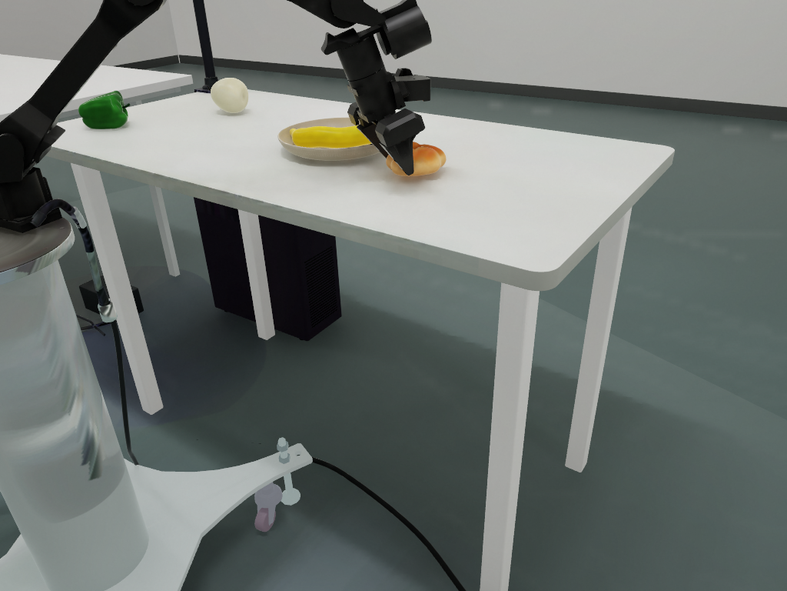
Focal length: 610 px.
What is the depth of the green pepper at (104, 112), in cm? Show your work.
True size ≈ 10.3 cm
Edges: (82, 120), (130, 104)
Apparent size = √((130 - 82)² + (120 - 104)²) = 51 px
Distance = focal length × true size / apparent size = 610 × 10.3 / 51 = 123.2 cm
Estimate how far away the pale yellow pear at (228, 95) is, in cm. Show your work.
True size ≈ 7.8 cm
Edges: (215, 103), (246, 87)
Apparent size = √((246 - 215)² + (103 - 87)²) = 35 px
Distance = focal length × true size / apparent size = 610 × 7.8 / 35 = 135.9 cm
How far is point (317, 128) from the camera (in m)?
1.068
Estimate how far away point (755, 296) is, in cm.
208.7
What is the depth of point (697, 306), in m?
2.040
